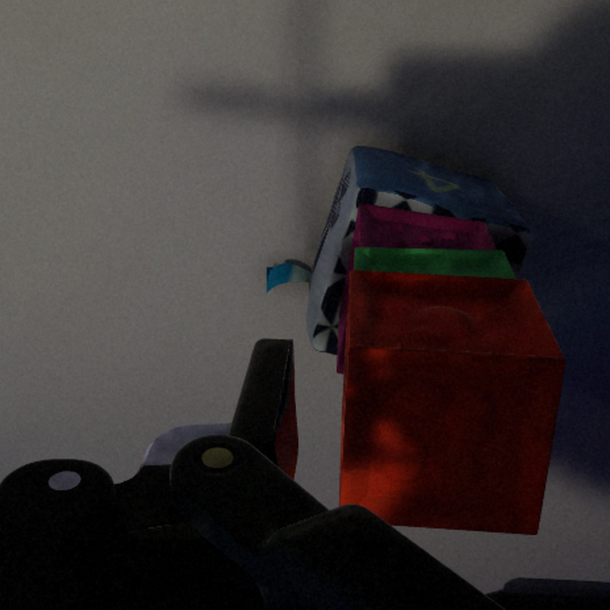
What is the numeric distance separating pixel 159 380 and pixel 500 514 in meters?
0.297

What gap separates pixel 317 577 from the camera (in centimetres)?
8.8

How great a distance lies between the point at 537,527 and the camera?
24.2 cm

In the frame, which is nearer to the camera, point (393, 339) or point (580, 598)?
point (580, 598)

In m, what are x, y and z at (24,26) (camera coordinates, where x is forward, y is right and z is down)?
(0.426, -0.136, -0.135)

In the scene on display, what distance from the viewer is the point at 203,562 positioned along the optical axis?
113 millimetres

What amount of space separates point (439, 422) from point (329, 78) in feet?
0.797

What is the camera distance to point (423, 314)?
0.818 ft

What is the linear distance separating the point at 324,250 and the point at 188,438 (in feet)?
0.978

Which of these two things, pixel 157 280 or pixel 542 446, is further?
pixel 157 280

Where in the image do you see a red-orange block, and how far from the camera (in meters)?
(480, 450), 0.237 meters

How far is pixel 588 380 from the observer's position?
0.496 meters

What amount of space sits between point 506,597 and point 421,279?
0.178m

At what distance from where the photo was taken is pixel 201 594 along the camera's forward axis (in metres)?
0.115

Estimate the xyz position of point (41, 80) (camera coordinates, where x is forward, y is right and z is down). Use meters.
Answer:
(0.436, -0.131, -0.111)

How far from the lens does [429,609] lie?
83 millimetres

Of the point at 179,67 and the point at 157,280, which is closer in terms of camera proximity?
the point at 179,67

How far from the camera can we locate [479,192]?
0.413m
